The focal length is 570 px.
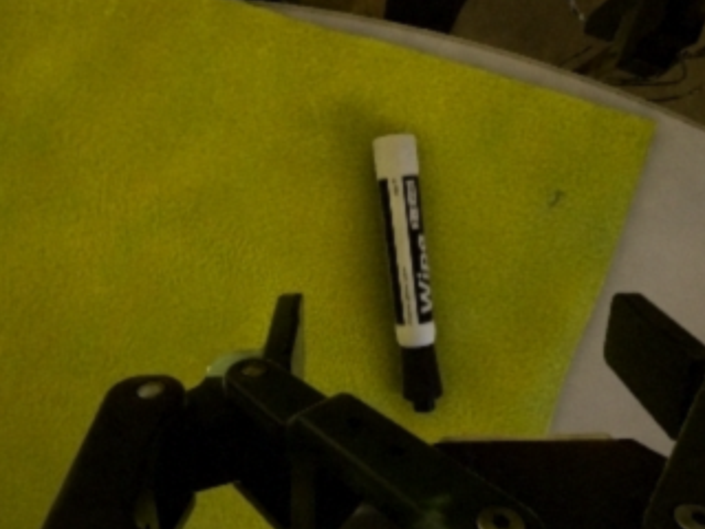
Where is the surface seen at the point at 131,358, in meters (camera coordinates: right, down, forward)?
(-0.102, 0.043, 0.268)

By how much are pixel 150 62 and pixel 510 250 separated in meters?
0.182

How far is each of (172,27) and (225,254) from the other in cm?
10.3

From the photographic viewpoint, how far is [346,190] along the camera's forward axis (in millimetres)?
259

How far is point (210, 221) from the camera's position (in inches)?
10.27

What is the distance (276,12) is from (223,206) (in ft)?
0.296

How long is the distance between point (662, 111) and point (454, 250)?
0.373 feet

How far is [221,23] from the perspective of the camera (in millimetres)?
254

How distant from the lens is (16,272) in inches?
10.33

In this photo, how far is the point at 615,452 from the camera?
93 mm

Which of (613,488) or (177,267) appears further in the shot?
(177,267)

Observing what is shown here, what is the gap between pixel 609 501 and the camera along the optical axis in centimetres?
8.3

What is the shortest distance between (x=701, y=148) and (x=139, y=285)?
0.265 metres

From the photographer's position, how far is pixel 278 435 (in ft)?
0.322

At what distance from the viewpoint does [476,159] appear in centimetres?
25.8

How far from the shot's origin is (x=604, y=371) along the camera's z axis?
0.888 ft

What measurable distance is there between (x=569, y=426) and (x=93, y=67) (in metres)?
0.274

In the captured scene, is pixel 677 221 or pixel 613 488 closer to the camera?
pixel 613 488

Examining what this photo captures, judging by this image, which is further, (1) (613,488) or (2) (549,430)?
(2) (549,430)

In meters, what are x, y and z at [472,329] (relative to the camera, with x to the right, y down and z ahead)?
(0.056, 0.030, 0.266)

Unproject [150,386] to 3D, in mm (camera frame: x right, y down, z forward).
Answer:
(-37, 22, 106)
